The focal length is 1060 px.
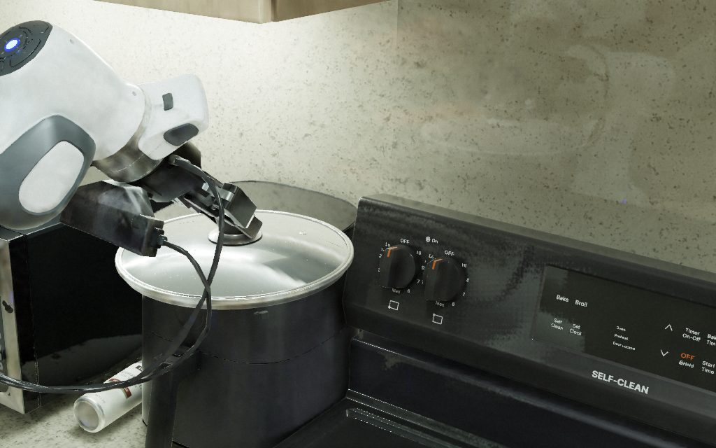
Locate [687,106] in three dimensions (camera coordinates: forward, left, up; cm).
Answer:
(118.5, -37.0, 13.1)

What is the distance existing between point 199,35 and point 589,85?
621 mm

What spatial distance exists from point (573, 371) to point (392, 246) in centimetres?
27.6

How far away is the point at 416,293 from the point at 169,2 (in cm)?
45.7

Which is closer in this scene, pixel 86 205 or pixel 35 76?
pixel 35 76

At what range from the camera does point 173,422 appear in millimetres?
1331

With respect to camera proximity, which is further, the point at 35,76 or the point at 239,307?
the point at 239,307

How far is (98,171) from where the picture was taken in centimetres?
163.8

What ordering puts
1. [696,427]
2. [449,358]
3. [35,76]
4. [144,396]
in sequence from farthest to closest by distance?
[144,396], [449,358], [696,427], [35,76]

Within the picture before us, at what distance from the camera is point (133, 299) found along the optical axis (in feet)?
5.146

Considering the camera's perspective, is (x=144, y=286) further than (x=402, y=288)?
No

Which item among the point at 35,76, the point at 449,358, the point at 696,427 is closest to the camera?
the point at 35,76

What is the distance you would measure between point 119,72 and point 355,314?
0.619m

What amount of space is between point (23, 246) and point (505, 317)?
0.628 meters

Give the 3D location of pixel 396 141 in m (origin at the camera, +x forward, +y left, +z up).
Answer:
(1.426, -0.051, 0.111)

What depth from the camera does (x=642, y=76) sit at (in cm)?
120.5

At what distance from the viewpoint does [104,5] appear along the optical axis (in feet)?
5.509

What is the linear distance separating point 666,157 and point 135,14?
2.819ft

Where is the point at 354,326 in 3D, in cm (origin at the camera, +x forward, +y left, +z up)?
(139.0, 0.5, -13.5)

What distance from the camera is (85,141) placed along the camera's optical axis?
0.951 m

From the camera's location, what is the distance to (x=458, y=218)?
1.291 meters

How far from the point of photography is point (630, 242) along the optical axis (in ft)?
4.164

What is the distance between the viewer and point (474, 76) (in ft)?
4.366
